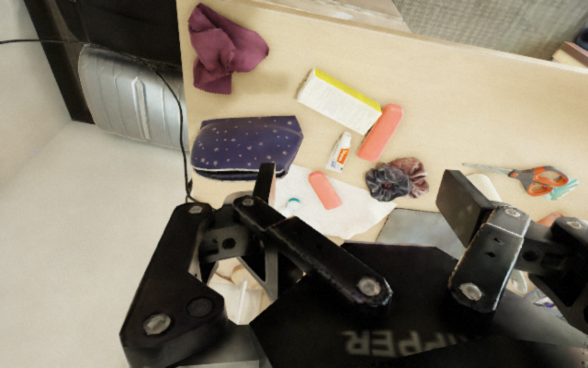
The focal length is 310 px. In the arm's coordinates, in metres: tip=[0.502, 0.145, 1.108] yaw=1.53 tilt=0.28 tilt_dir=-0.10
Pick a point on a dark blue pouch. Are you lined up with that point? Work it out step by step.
Dark blue pouch: at (272, 138)
Going straight down, the gripper lands: above the image
Offset right in the image ≈ -0.079 m
Offset up in the image ≈ -0.185 m
Image right, in the arm's axes = (cos(yaw), sin(yaw)) = (cos(1.53), sin(1.53)) = (0.041, 0.999)
Image up, in the arm's axes = (-sin(yaw), cos(yaw)) = (-0.999, 0.041)
Move = offset right · image right + offset up · image up = -0.079 · (0.041, 0.999) + (-0.185) · (-0.999, 0.041) = (0.182, -0.087) m
New position = tip + move = (0.502, 0.145) + (0.182, -0.087) = (0.684, 0.058) m
Distance to move = √(0.182² + (-0.087)²) = 0.202 m
Lined up (within 0.02 m)? 0.202 ≥ 0.02, so no
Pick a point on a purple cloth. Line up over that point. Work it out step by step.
Purple cloth: at (245, 49)
Going straight down, the gripper lands: above the image
Offset right in the image ≈ -0.122 m
Offset up in the image ≈ -0.067 m
Image right, in the arm's axes = (cos(yaw), sin(yaw)) = (cos(1.53), sin(1.53)) = (0.041, 0.999)
Image up, in the arm's axes = (-sin(yaw), cos(yaw)) = (-0.999, 0.041)
Move = offset right · image right + offset up · image up = -0.122 · (0.041, 0.999) + (-0.067) · (-0.999, 0.041) = (0.062, -0.125) m
New position = tip + move = (0.502, 0.145) + (0.062, -0.125) = (0.564, 0.020) m
Distance to move = √(0.062² + (-0.125)²) = 0.140 m
Lined up to begin with (within 0.02 m)? 0.140 ≥ 0.02, so no
